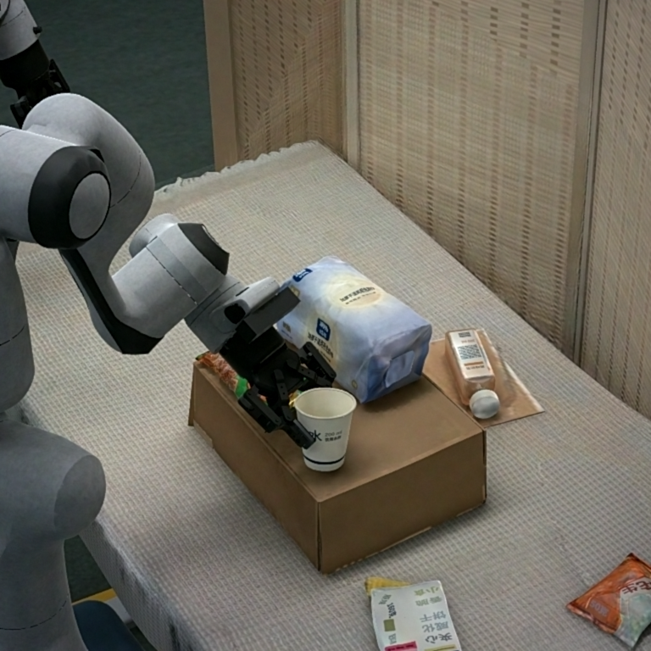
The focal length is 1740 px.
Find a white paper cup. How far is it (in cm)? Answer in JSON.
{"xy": [314, 406], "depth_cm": 221.3}
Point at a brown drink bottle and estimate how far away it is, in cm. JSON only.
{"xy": [472, 362], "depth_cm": 250.4}
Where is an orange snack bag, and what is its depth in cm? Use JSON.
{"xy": [609, 602], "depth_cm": 214.5}
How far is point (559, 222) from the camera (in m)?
2.806
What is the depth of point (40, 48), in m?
2.475
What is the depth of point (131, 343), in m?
2.087
